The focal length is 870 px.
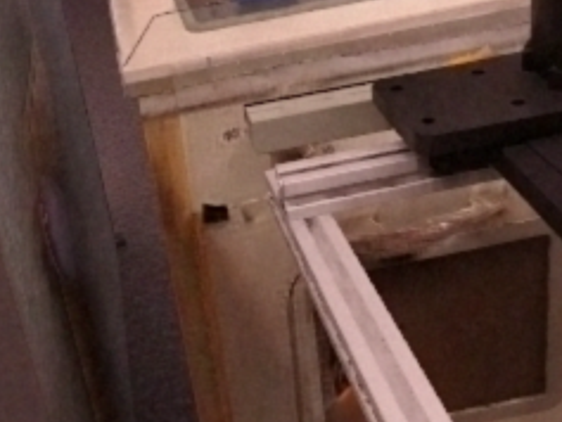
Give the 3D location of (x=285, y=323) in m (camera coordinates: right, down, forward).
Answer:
(0.002, 0.085, 0.672)

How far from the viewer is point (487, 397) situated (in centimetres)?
75.6

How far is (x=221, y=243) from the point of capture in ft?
2.055

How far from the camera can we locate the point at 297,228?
1.274ft

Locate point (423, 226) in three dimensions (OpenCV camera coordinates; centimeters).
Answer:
(9.7, 1.0, 62.7)

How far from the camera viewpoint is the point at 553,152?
37.6 cm

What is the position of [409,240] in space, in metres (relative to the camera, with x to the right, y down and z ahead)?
(0.092, 0.021, 0.661)

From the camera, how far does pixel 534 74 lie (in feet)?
1.360

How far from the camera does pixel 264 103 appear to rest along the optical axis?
46.6 centimetres

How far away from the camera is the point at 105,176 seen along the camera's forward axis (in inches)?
73.12

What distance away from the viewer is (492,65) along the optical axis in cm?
43.0

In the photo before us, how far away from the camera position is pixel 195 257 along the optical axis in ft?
2.073
